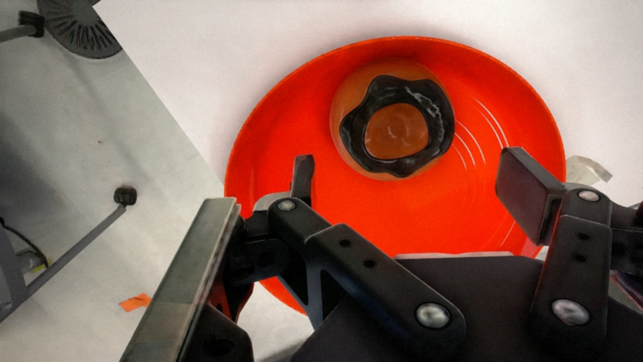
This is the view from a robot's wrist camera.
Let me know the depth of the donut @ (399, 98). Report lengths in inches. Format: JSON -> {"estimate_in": 6.9}
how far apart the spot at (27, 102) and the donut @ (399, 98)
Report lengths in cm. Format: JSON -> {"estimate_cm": 122.0}
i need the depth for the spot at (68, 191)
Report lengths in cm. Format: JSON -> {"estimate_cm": 118.5}
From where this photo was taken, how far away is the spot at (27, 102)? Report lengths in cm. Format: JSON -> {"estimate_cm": 105.5}
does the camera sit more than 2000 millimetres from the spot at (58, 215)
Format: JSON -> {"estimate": false}
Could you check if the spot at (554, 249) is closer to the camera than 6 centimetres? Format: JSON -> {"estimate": false}
